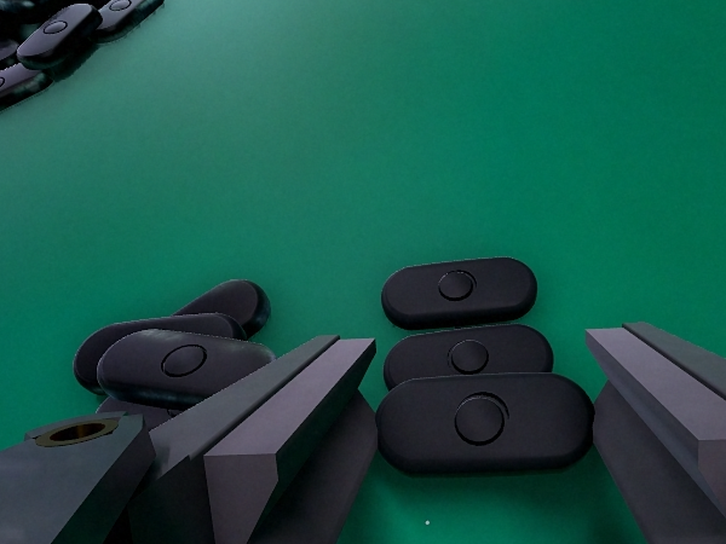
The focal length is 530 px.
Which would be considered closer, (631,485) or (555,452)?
(631,485)

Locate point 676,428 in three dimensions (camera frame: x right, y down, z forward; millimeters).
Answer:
(34, 17, 52)

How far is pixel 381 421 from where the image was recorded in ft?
0.350

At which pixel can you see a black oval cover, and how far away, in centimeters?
(564, 437), 9.5 centimeters

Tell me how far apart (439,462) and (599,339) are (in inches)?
1.50

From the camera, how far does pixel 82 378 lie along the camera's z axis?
0.495ft

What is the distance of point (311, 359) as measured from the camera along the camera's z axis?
0.305ft

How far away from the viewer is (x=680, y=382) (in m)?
0.063

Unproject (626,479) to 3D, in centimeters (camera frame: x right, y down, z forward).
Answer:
(4.0, 3.2, 7.3)

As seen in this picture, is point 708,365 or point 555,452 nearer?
point 708,365

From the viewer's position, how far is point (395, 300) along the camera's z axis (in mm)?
152

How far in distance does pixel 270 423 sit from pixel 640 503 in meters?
0.051

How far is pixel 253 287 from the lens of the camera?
0.544 ft

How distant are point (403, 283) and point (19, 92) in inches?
7.99

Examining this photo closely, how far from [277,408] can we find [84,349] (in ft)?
0.348

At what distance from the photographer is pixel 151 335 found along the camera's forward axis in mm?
146

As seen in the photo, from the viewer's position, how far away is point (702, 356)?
0.233 feet

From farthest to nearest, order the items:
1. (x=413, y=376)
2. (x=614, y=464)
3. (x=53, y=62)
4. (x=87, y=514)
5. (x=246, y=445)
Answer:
(x=53, y=62)
(x=413, y=376)
(x=614, y=464)
(x=246, y=445)
(x=87, y=514)
